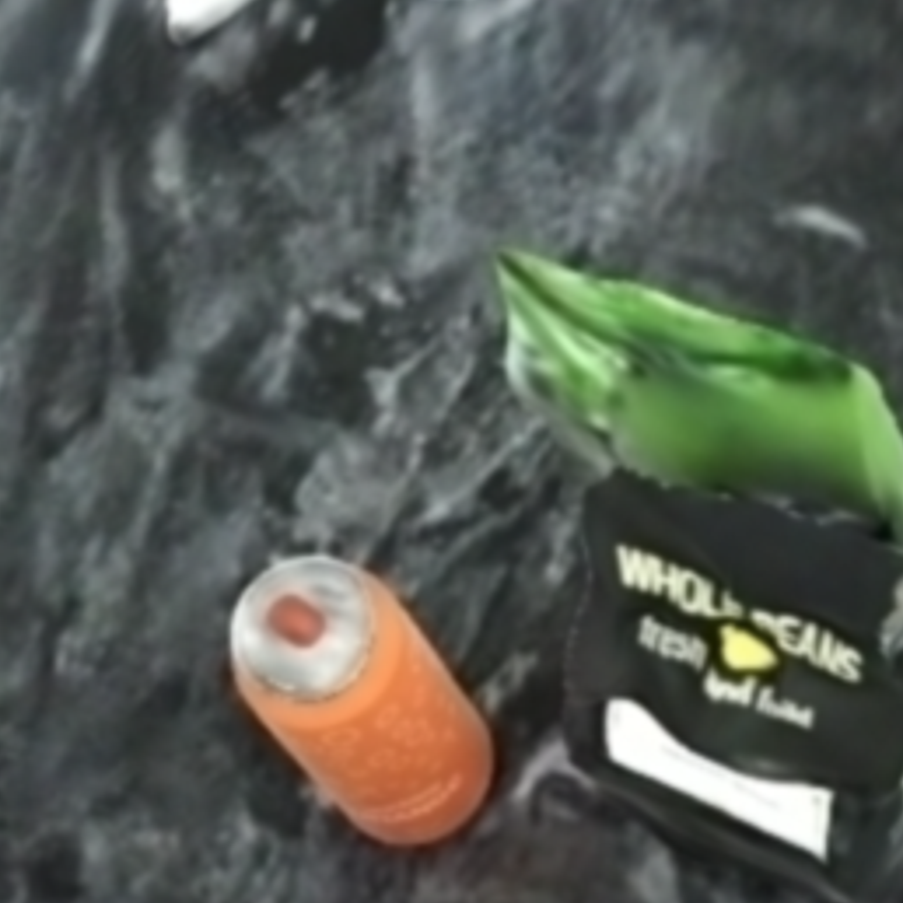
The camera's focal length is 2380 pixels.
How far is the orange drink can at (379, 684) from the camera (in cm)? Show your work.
Real size ≈ 6.5 cm
Edges: (291, 755), (430, 644)
Size in pixels = √((430 - 291)² + (755 - 644)²) = 178 px
Distance = focal length × real size / size in pixels = 2380 × 6.5 / 178 = 86.9 cm
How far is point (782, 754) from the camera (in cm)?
82.2
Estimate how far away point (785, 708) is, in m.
0.810
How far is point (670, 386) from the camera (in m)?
0.850
